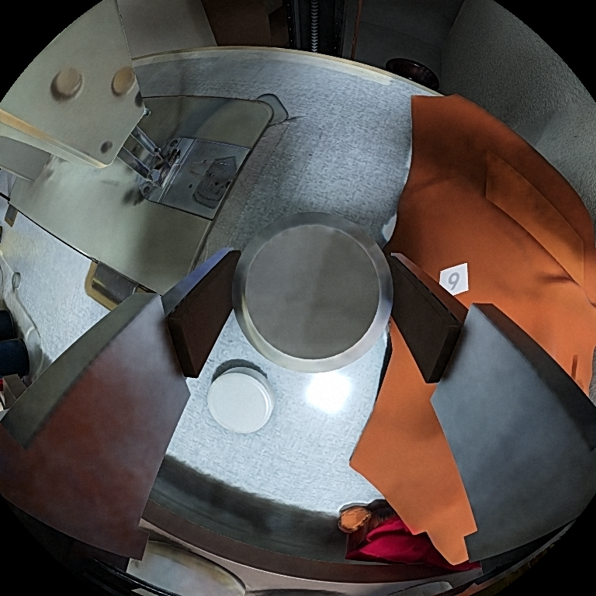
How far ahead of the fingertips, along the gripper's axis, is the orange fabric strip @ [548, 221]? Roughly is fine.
8 centimeters
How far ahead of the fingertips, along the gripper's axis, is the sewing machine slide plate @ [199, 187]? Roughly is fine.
10 centimeters
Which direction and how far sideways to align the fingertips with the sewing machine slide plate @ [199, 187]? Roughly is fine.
Left: 8 centimeters
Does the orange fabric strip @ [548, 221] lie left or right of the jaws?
Right
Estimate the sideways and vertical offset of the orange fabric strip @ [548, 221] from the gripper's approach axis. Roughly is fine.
Right: 22 centimeters, up: 3 centimeters
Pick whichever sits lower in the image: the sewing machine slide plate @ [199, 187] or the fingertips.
The fingertips
